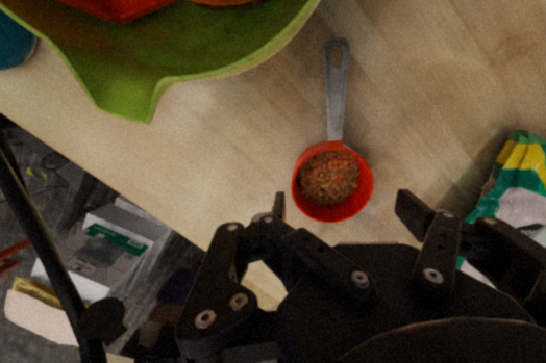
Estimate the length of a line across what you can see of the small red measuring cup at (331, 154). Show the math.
Actual span ≈ 15.7 cm
Opposite edges: (331, 37), (331, 222)
Apparent span = 222 − 37 = 185 px
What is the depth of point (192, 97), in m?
0.186
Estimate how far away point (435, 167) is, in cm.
21.3
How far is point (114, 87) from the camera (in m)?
0.112
